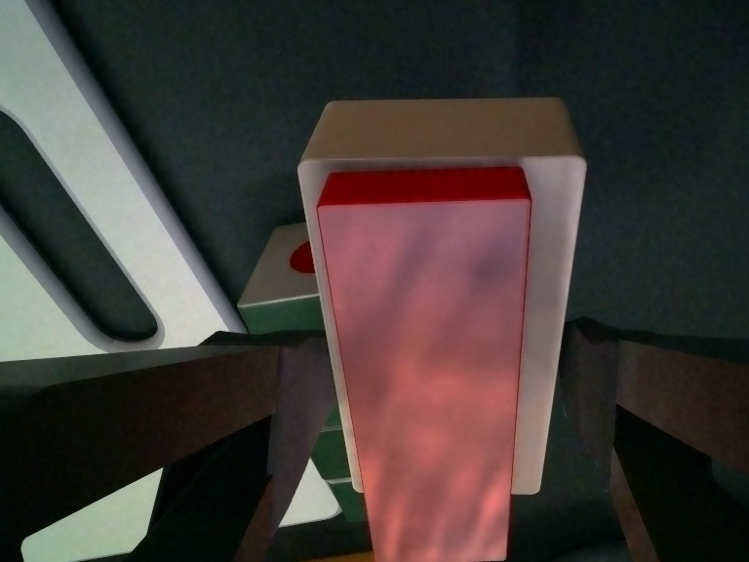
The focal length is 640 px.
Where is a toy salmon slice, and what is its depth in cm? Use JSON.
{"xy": [428, 454], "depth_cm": 9.9}
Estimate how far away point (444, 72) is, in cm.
15.3
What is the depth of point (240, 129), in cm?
16.1
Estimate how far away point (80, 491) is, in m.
0.047
